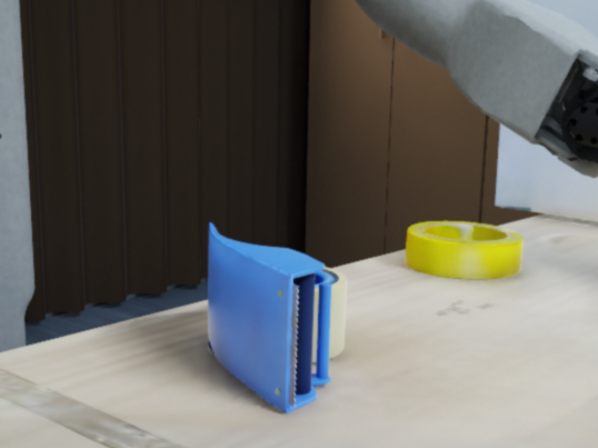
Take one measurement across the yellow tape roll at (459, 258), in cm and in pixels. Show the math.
Physical span: about 10.4 cm
Edge pixels: (405, 246), (522, 254)
Span in the image = sqrt((522 - 405)^2 + (254 - 246)^2) = 117 px
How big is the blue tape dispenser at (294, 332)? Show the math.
Physical span: about 8.9 cm
Edge pixels: (207, 304), (343, 349)
Span in the image = sqrt((343 - 207)^2 + (349 - 304)^2) = 143 px
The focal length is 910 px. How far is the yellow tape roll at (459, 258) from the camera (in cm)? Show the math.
Depth = focal length * physical span / span in the image = 910 * 10.4 / 117 = 80.9 cm
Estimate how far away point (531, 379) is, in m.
0.545
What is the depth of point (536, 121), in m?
0.781
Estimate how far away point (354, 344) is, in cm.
60.1
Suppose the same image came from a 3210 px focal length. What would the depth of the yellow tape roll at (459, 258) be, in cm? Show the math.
Depth = focal length * physical span / span in the image = 3210 * 10.4 / 117 = 285.3 cm
